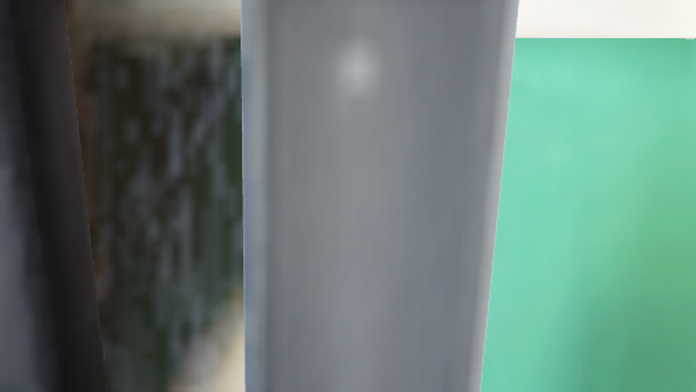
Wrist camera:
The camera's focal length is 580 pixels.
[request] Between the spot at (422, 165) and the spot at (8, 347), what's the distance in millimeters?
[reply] Approximately 67 mm.
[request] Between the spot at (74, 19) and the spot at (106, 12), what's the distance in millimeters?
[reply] Approximately 13 mm.
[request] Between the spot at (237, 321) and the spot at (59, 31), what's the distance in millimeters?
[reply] Approximately 164 mm.
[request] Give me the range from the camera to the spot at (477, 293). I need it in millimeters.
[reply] Approximately 57 mm.
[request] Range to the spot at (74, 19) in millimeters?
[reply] Approximately 95 mm.
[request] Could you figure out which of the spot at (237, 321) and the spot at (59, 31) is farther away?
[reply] The spot at (237, 321).
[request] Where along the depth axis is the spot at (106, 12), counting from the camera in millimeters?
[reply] Approximately 107 mm.
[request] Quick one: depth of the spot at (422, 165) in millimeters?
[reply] Approximately 54 mm.
